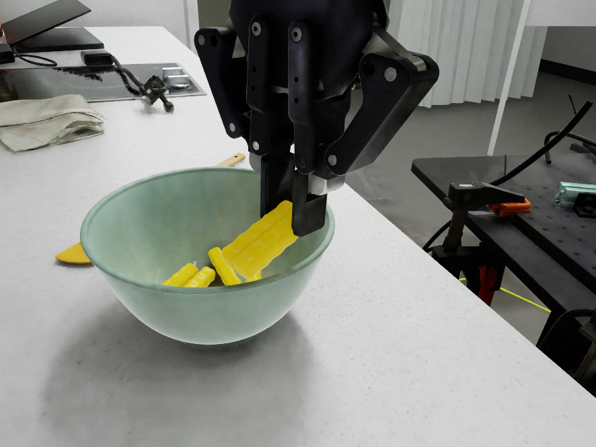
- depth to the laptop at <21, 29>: 125.3 centimetres
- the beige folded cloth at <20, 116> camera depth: 69.3 centimetres
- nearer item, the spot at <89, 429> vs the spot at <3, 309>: the spot at <89, 429>
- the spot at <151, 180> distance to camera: 36.1 centimetres
